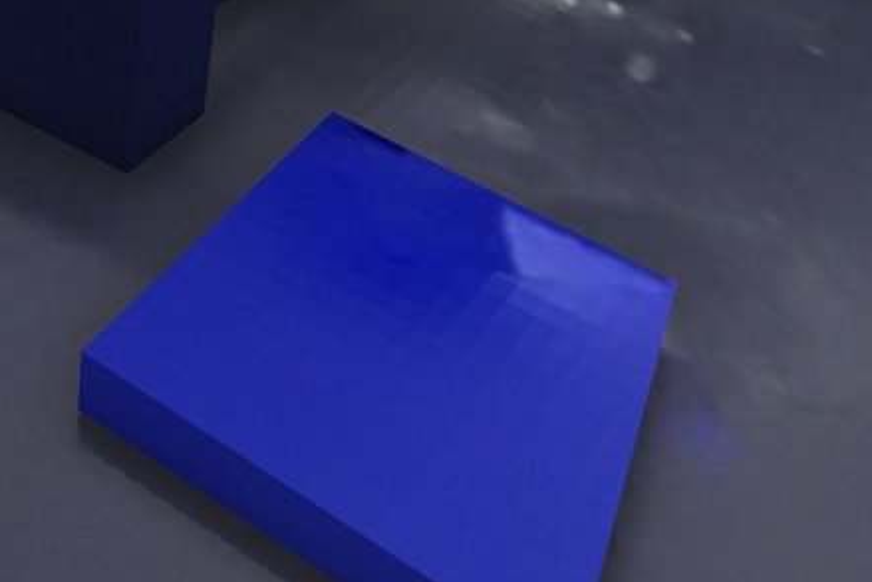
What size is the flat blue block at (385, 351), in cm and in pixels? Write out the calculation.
Real span ≈ 5.1 cm
Opposite edges: (205, 232), (617, 506)
Apparent span = √((617 − 205)² + (506 − 232)²) = 495 px
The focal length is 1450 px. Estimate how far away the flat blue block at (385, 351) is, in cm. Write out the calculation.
Distance = focal length × real span ÷ apparent span = 1450 × 5.1 ÷ 495 = 14.9 cm
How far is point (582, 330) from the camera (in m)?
0.153
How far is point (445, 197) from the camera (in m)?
0.163
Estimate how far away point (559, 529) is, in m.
0.133
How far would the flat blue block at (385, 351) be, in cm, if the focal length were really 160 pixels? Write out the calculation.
Distance = focal length × real span ÷ apparent span = 160 × 5.1 ÷ 495 = 1.6 cm
